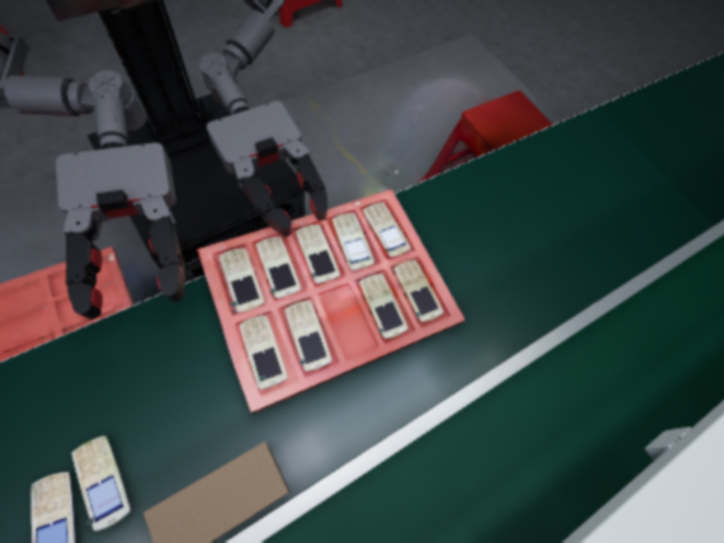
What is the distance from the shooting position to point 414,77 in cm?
231.0

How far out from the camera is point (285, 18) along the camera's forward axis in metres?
2.352

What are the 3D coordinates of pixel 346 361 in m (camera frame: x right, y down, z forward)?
(-0.028, 0.168, 0.806)

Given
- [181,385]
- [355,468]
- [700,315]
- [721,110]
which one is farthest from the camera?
[721,110]

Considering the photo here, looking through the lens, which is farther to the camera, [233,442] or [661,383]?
[661,383]

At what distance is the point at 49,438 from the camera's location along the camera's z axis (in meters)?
0.734

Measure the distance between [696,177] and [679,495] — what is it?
3.894 feet

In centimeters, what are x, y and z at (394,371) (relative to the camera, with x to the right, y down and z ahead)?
(6.4, 19.4, 82.7)

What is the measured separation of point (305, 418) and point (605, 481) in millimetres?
567

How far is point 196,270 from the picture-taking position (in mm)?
1583

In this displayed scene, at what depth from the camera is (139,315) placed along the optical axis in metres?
0.835

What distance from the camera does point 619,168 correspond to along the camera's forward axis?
1.114 metres

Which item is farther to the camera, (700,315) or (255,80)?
(255,80)

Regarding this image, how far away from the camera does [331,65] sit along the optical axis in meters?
2.290

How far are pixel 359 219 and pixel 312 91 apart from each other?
4.934ft

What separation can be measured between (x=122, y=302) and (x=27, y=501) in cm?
54.3

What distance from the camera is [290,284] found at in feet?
2.828
